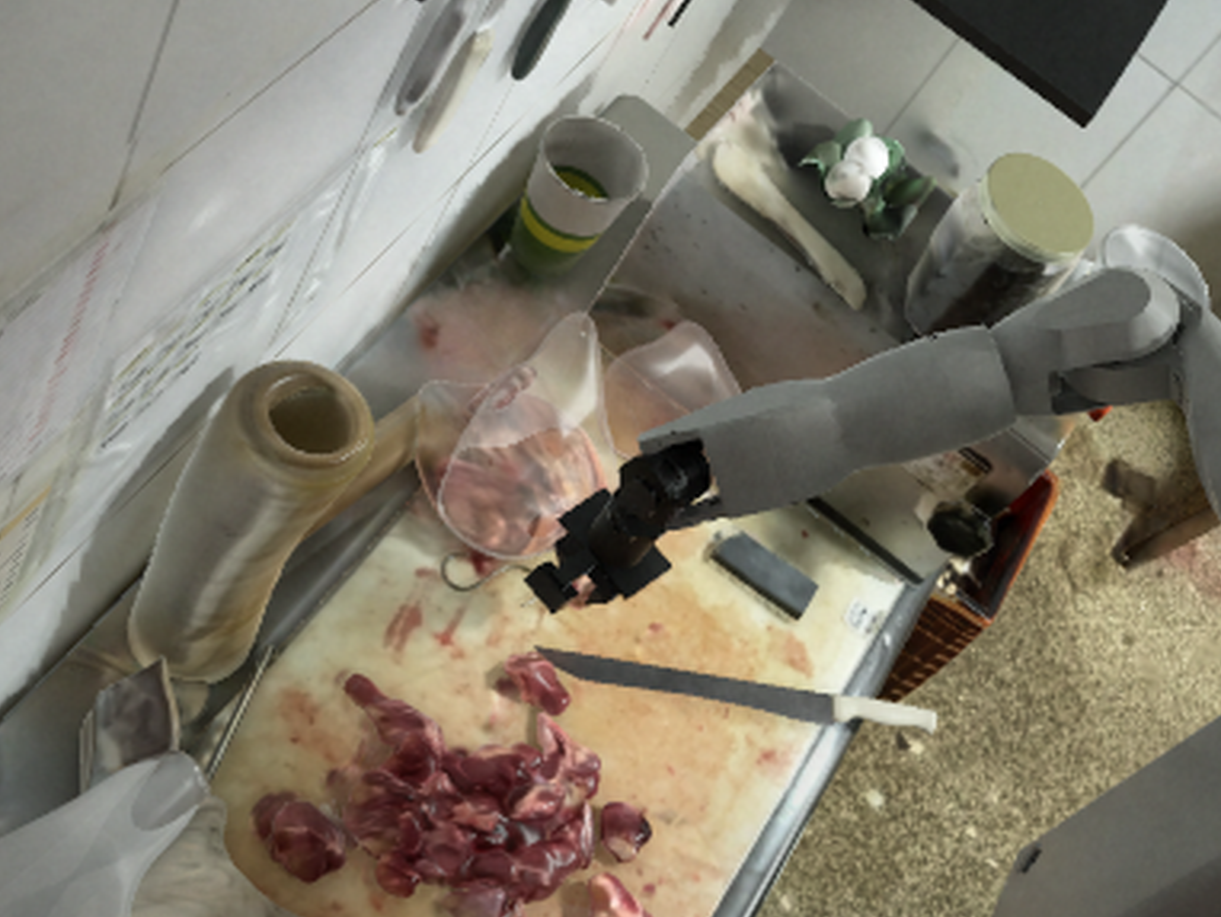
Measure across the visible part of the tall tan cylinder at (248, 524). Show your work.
Real size ≈ 10.8 cm
Edges: (179, 481), (290, 550)
Size in pixels = √((290 − 179)² + (550 − 481)²) = 131 px
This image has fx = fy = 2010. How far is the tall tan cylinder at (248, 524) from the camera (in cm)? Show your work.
Depth = focal length × real size / size in pixels = 2010 × 10.8 / 131 = 165.7 cm
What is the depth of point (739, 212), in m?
2.07
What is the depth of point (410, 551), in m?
2.01
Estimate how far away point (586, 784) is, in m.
1.95
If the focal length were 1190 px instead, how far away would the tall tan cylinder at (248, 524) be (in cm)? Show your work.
Depth = focal length × real size / size in pixels = 1190 × 10.8 / 131 = 98.1 cm
